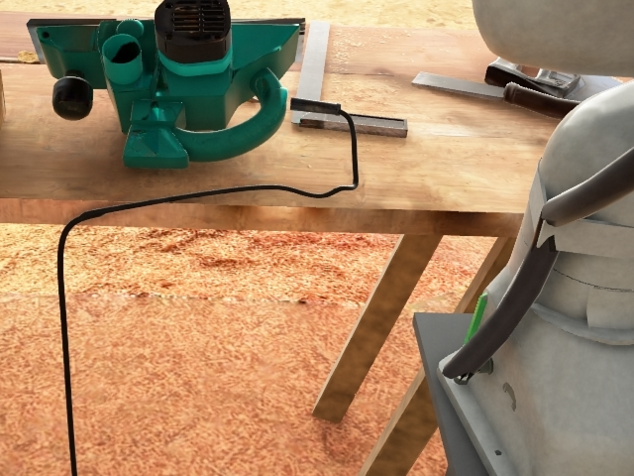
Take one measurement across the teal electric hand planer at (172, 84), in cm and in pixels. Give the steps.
Actual span: about 26.7 cm
Opposite edges: (51, 101), (289, 68)
Apparent span = sqrt((289 - 51)^2 + (101 - 68)^2) = 240 px
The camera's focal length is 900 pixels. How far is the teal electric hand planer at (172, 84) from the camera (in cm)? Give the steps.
Depth = focal length * actual span / apparent span = 900 * 26.7 / 240 = 100.1 cm
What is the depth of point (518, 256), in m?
0.664
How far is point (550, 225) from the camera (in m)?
0.591
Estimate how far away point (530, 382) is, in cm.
63.6
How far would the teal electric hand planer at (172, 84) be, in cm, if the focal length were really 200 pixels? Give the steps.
Depth = focal length * actual span / apparent span = 200 * 26.7 / 240 = 22.2 cm
